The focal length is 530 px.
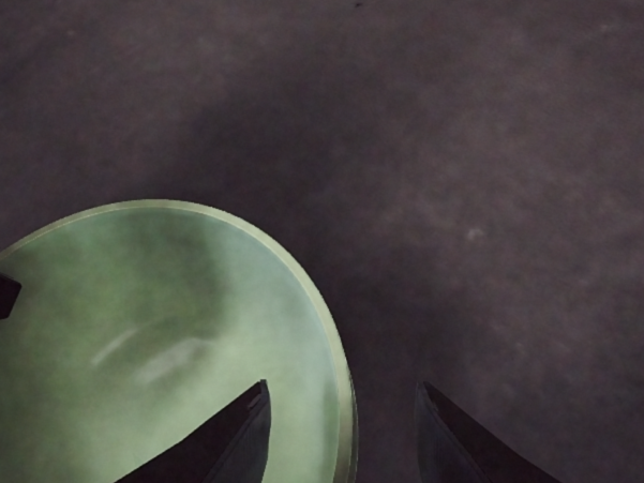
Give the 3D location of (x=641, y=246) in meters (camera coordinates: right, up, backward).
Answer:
(0.127, -0.002, -0.211)

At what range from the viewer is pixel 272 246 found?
5.72 inches

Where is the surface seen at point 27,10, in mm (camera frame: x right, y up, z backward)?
(-182, 143, -336)

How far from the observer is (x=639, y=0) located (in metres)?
0.28

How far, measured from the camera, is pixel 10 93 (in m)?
0.30

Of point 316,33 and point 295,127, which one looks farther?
point 316,33

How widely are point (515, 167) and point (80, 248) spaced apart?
179 millimetres

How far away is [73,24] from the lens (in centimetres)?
32.3

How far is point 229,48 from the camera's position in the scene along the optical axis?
0.30 meters

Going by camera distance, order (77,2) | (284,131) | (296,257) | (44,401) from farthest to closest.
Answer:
(77,2) → (284,131) → (296,257) → (44,401)

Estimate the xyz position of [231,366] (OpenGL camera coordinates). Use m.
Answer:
(-0.031, -0.044, -0.184)

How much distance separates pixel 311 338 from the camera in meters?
0.15

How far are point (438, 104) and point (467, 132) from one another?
0.071ft

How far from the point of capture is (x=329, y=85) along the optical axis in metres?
0.27

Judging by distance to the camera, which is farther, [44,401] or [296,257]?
[296,257]

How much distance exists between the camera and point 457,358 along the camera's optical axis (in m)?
0.20

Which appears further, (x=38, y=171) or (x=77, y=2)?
(x=77, y=2)

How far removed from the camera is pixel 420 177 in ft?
0.79

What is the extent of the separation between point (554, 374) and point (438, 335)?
1.70 inches

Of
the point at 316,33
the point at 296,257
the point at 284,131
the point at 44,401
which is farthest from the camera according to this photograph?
the point at 316,33

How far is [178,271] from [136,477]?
0.10 metres

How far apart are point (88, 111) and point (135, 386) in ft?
0.54

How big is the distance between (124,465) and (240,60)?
0.21 metres
